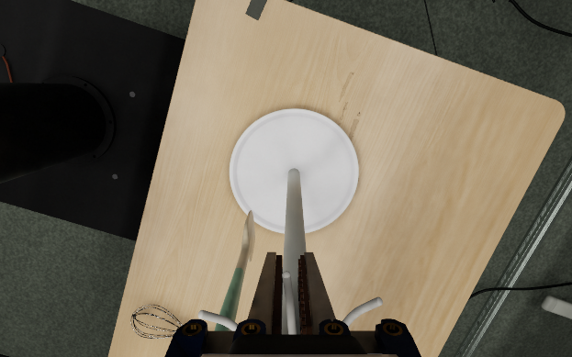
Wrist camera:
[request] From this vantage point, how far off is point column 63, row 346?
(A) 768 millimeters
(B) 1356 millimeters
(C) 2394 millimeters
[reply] B
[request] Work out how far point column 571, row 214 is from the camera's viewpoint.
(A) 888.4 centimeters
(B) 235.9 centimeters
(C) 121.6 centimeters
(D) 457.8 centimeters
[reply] C
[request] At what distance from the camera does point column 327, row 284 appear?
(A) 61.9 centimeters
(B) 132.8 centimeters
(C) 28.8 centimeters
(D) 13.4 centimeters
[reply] A
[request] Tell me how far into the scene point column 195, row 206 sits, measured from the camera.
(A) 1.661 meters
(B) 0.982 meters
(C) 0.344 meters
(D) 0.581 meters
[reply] D
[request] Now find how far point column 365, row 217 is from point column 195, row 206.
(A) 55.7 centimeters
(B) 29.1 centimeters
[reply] B
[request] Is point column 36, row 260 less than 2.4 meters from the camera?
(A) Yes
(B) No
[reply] A
